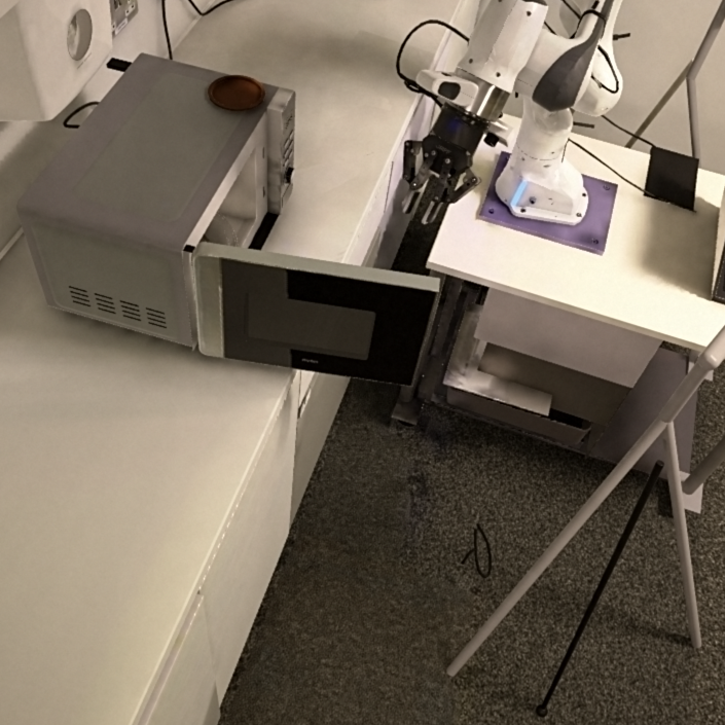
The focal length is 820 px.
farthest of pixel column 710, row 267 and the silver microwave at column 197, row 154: Pixel column 710, row 267.
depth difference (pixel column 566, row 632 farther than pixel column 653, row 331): 31 centimeters.
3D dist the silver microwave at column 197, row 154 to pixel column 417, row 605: 130 centimeters.
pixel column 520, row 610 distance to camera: 213 centimeters.
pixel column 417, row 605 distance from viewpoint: 211 centimeters.
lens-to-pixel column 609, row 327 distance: 191 centimeters.
